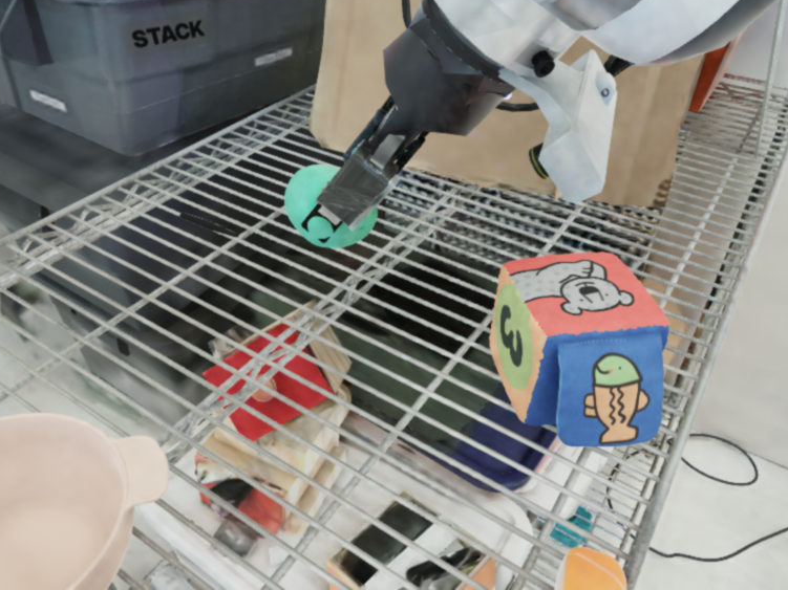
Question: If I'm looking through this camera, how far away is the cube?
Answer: ~0.389 m

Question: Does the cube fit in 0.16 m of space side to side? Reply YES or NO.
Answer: YES

